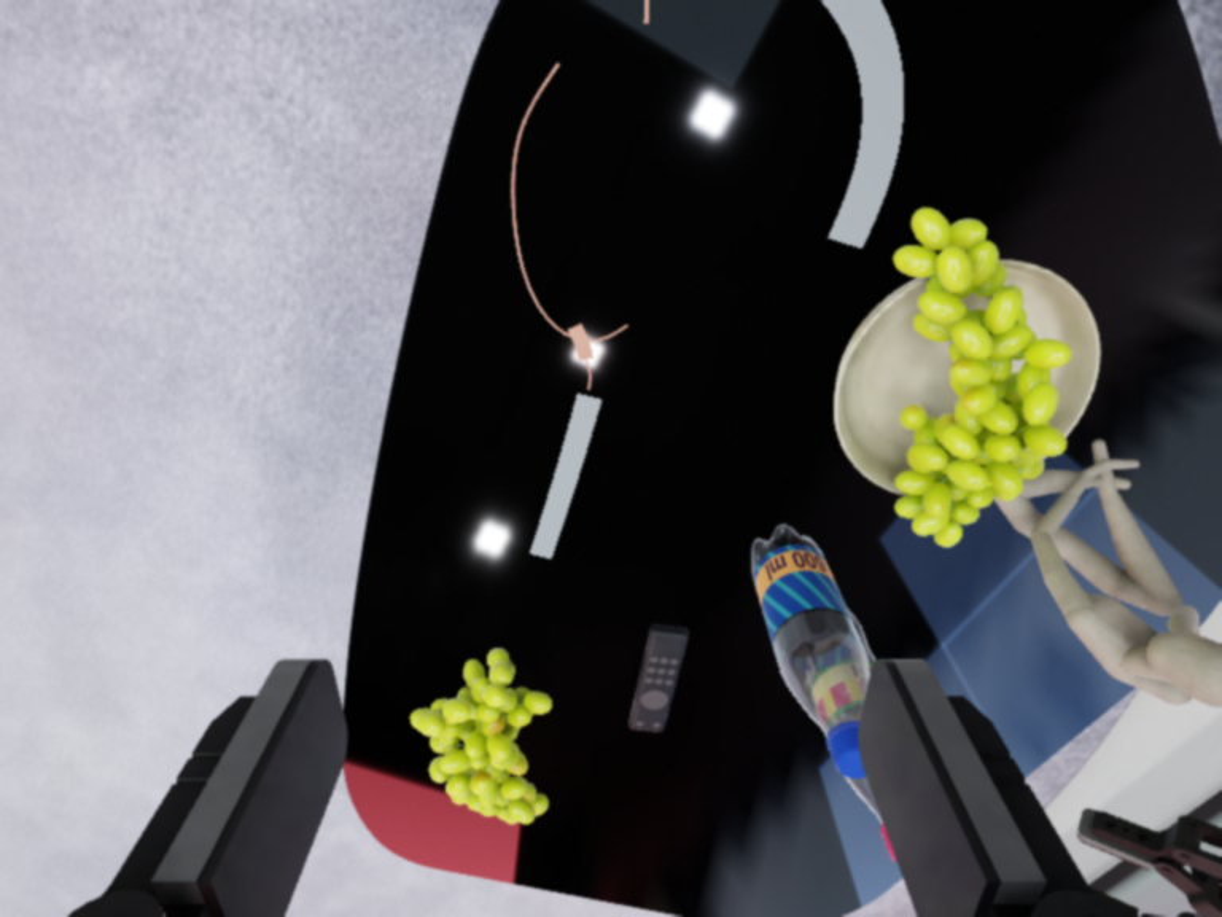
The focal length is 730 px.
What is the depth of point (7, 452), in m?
1.03
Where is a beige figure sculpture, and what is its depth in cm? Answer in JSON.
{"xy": [1192, 671], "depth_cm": 45.7}
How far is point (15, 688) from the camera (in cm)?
125.5
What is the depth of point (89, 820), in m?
1.43
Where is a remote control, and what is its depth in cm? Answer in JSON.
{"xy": [657, 671], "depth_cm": 72.0}
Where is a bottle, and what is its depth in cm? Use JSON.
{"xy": [802, 632], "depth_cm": 52.7}
